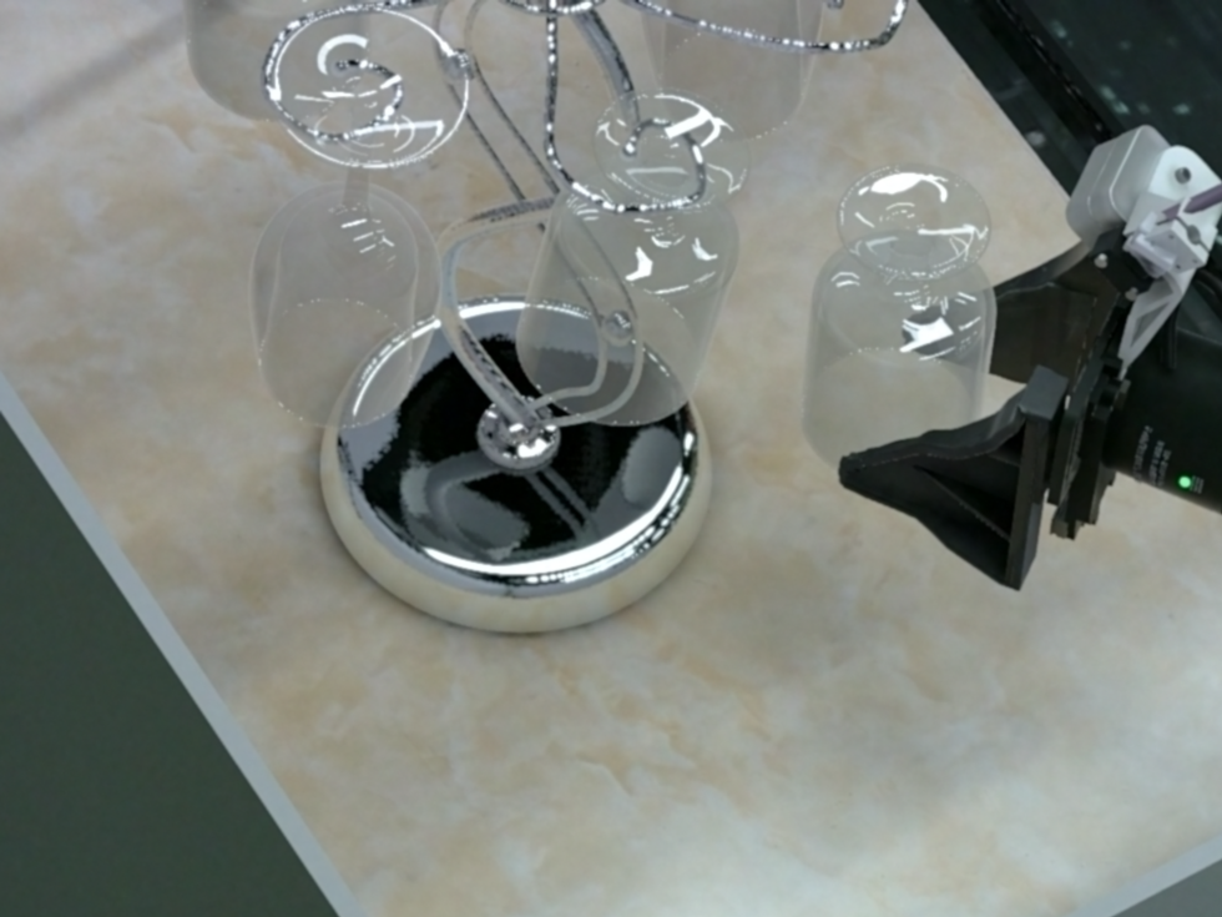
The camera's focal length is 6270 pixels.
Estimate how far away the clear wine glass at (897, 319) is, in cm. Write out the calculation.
Real size ~ 6.8 cm
Endpoints: (809, 310), (993, 329)
Size in the image = sqrt((993 - 809)**2 + (329 - 310)**2) = 185 px
Distance = focal length * real size / size in the image = 6270 * 6.8 / 185 = 230.5 cm
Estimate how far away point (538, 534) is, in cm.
244.1
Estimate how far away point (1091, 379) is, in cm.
222.7
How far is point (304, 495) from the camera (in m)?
2.47
